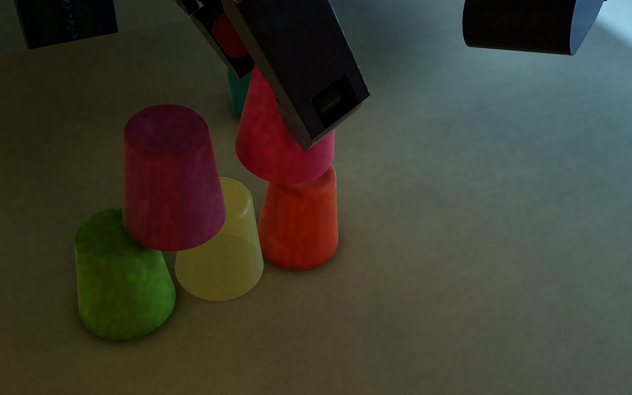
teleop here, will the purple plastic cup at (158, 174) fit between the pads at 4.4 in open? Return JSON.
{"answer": true}
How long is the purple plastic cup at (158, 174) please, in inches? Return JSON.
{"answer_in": 4.0}
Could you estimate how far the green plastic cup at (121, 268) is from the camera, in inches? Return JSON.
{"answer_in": 16.7}
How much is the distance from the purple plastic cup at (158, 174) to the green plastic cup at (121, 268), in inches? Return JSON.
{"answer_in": 3.2}
